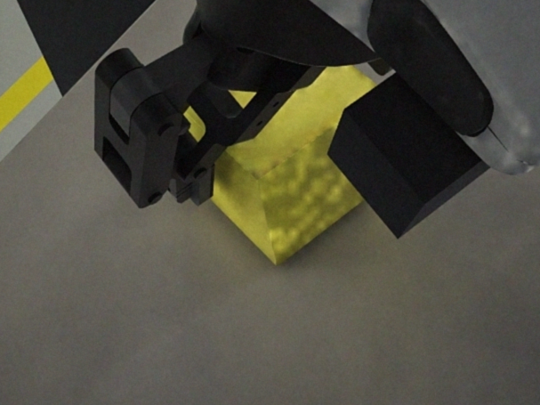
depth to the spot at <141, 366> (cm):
33.7
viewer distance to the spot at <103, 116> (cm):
26.3
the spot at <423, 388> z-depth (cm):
31.8
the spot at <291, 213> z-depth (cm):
33.4
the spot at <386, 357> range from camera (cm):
32.7
